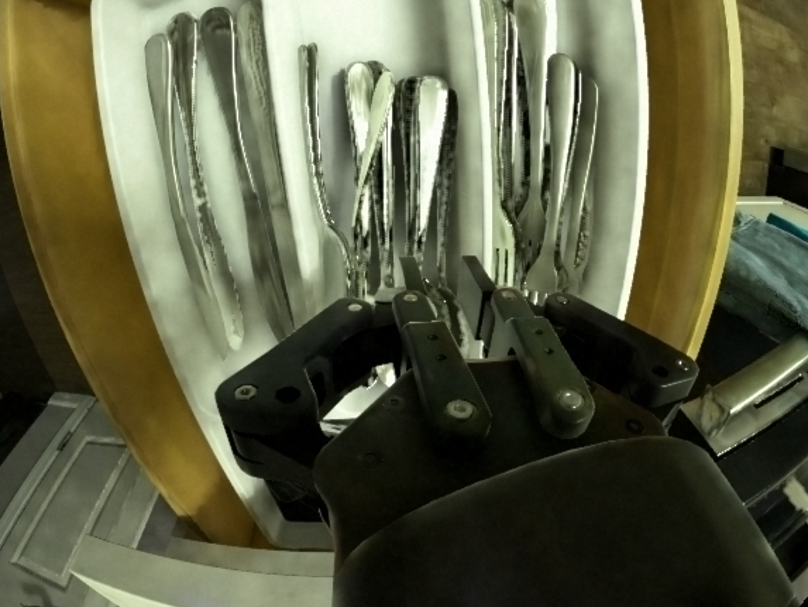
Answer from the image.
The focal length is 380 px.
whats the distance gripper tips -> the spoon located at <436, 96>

9.2cm

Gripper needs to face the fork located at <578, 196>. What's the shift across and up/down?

9.3cm right / 3.0cm up

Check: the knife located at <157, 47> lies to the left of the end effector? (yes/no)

Yes

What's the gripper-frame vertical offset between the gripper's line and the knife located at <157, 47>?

11.9cm up

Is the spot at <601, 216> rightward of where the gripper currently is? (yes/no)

Yes

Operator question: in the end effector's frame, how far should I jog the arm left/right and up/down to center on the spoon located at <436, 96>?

0.4cm right / 8.0cm up

